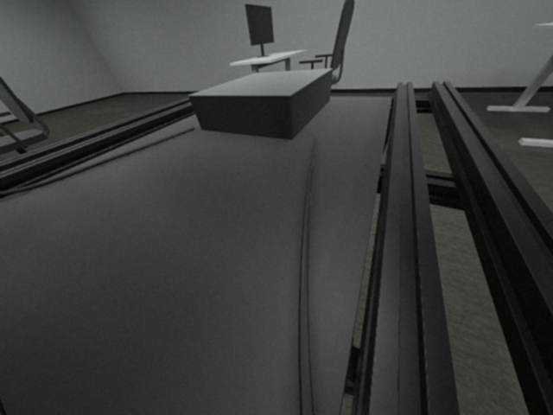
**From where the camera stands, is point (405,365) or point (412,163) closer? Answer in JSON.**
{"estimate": "point (405,365)"}

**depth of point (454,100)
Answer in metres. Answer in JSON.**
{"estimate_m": 0.311}

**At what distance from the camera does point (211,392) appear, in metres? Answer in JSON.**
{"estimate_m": 0.090}

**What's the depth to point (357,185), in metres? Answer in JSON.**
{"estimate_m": 0.199}

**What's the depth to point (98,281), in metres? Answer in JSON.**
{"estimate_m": 0.144}

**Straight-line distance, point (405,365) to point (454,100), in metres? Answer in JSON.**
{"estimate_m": 0.444}

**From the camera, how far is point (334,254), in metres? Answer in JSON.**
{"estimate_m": 0.140}

